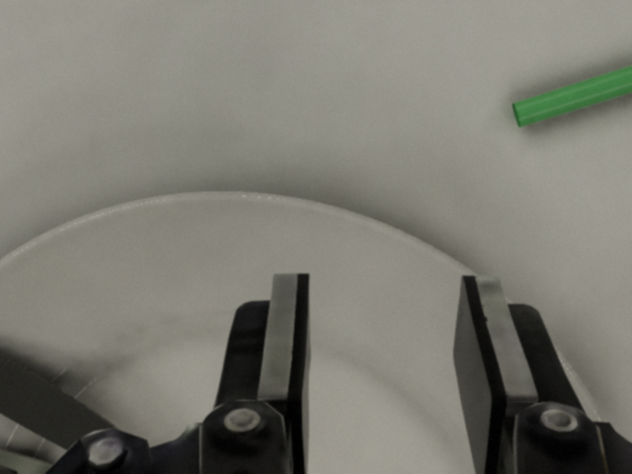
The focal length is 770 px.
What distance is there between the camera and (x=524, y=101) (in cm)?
23.4

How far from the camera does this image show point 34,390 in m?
0.24

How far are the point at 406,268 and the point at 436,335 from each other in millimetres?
23

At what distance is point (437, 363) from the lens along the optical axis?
9.15 inches

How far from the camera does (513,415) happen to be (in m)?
0.12

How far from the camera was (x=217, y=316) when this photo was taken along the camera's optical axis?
0.24 metres

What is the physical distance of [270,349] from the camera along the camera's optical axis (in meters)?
0.13

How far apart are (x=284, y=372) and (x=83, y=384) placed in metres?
0.16

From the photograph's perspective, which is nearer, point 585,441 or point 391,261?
point 585,441

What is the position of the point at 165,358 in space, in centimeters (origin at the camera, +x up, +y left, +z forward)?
(-4.0, 5.0, 25.6)

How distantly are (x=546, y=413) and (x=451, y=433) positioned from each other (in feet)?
0.46

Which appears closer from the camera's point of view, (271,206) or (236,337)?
(236,337)

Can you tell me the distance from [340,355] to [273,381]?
0.13 meters

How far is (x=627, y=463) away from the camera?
0.11 meters

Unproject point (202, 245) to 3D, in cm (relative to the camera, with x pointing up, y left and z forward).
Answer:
(-0.3, 3.4, 23.2)

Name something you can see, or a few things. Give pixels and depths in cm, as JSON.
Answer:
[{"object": "green straw", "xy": [547, 107], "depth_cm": 23.2}]

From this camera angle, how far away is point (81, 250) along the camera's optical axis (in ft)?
0.77

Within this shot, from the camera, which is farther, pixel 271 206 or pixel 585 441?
pixel 271 206
